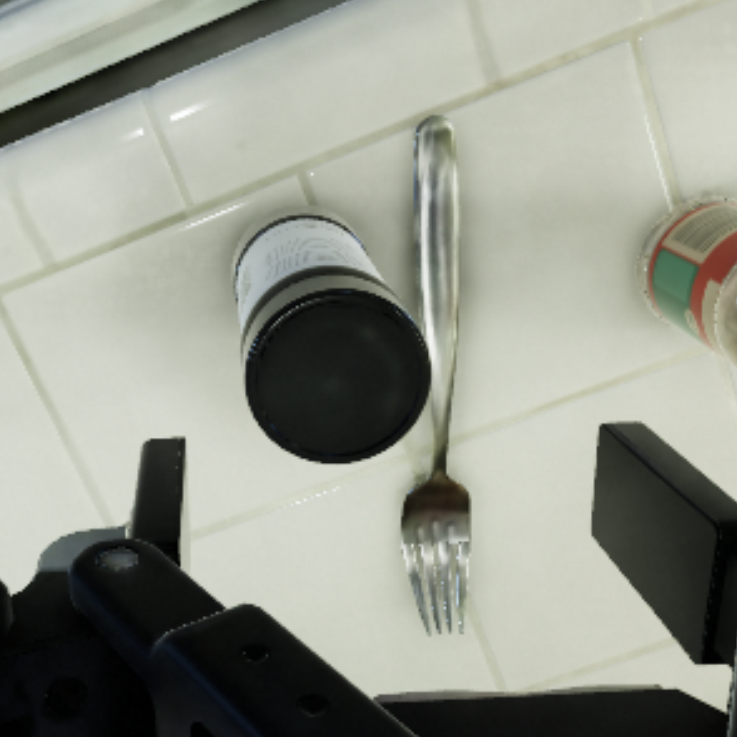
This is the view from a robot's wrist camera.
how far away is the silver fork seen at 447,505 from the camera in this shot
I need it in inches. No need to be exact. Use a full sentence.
By my estimate, the silver fork seen at 447,505 is 14 inches from the camera.
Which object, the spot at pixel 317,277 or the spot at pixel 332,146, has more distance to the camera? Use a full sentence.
In this photo, of the spot at pixel 317,277 and the spot at pixel 332,146, the more distant one is the spot at pixel 332,146.
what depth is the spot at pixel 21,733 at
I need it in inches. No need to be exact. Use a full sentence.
The estimated depth of the spot at pixel 21,733 from the camera is 4 inches.
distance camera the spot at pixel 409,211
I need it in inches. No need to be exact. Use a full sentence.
By my estimate, the spot at pixel 409,211 is 13 inches from the camera.
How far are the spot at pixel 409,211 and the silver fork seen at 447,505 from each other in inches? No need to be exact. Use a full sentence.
The actual distance between the spot at pixel 409,211 and the silver fork seen at 447,505 is close to 4 inches.
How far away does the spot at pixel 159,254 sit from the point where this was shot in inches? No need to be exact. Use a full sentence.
Looking through the camera, the spot at pixel 159,254 is about 13 inches away.
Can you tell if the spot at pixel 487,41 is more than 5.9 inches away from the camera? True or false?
true
